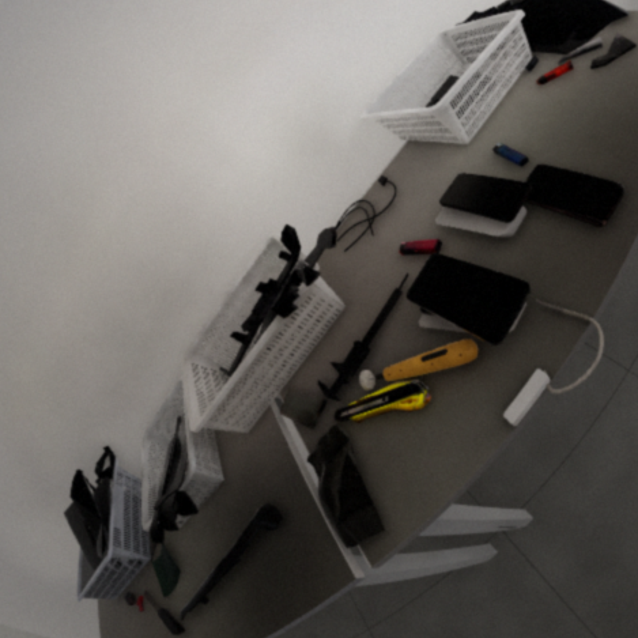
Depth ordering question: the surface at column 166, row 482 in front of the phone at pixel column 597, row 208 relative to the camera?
Nope
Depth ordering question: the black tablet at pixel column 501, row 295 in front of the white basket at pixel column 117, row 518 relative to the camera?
Yep
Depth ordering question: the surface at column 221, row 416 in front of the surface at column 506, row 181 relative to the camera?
Nope
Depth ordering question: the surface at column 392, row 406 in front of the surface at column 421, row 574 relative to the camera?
Yep
